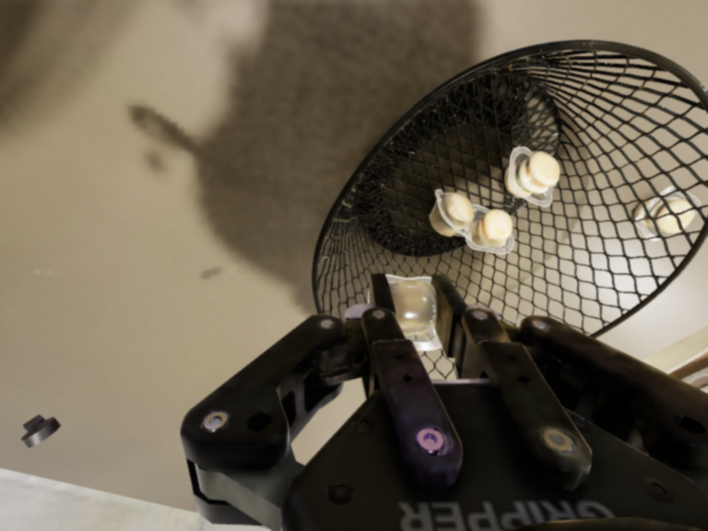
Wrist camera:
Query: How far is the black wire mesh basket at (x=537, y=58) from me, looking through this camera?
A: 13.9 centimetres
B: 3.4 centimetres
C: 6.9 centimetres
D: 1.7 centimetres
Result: A
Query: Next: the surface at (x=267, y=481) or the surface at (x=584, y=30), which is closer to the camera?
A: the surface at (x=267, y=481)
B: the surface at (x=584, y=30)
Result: A
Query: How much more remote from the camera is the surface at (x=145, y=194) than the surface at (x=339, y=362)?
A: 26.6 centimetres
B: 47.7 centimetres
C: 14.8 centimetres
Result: C
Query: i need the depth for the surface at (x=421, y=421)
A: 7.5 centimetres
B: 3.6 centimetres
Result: A
